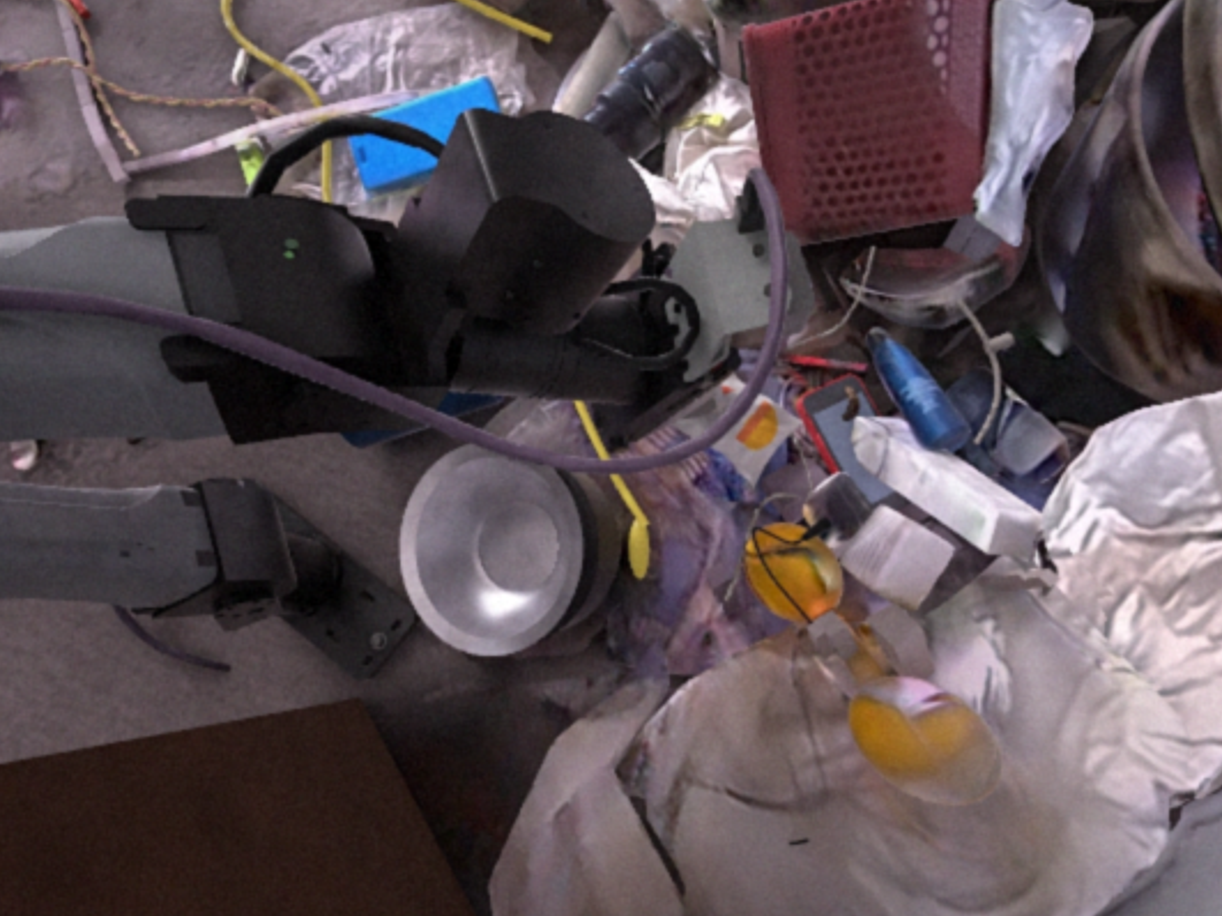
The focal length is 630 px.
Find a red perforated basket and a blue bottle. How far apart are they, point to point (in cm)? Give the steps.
Red perforated basket: pixel (882, 79), depth ≈ 42.2 cm
Blue bottle: pixel (917, 410), depth ≈ 46.6 cm
Difference across the image ≈ 21.7 cm
Depth difference = 46.6 - 42.2 = 4.4 cm
Straight-line distance = sqrt(difference across the image^2 + depth difference^2) = sqrt(21.7^2 + 4.4^2) = 22.1 cm
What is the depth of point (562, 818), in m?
0.417
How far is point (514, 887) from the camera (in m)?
0.403
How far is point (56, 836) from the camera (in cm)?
25.6
